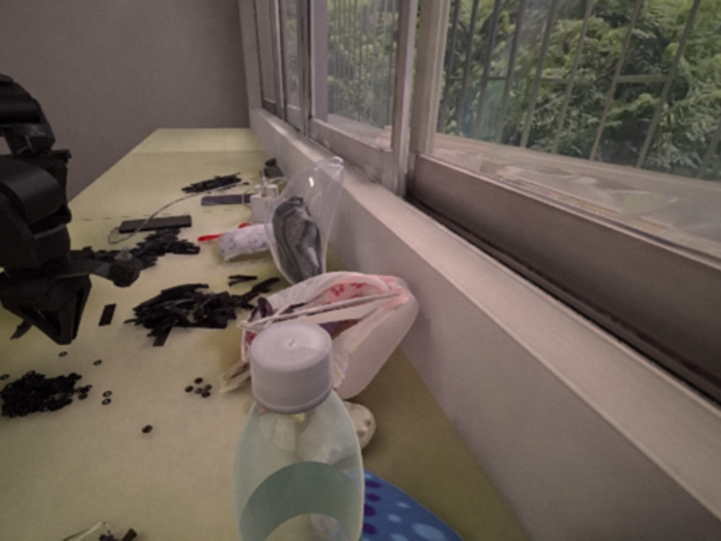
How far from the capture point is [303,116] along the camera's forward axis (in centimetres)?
125.6

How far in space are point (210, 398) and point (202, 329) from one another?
0.138m

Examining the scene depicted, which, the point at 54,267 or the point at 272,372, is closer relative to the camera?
the point at 272,372

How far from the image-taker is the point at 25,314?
16.38 inches

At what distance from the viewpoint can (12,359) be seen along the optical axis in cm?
45.6

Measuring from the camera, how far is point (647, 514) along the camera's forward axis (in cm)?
20.0

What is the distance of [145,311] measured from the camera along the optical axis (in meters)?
0.550

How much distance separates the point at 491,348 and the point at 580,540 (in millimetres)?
135

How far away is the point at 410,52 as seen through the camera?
1.886 feet

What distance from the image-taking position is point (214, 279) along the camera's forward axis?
2.145 ft

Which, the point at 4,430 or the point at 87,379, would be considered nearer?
the point at 4,430

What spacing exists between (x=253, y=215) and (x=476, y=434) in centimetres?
65.8

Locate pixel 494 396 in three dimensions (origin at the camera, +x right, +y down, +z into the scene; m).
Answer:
(0.113, 0.107, 0.316)

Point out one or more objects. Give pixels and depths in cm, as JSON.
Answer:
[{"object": "smartphone", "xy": [207, 200], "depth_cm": 104.2}]

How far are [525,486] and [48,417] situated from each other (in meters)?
0.457

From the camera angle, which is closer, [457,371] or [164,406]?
[457,371]

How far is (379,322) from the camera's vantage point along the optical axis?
36.6 centimetres

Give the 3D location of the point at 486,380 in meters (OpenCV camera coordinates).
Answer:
(0.109, 0.095, 0.324)
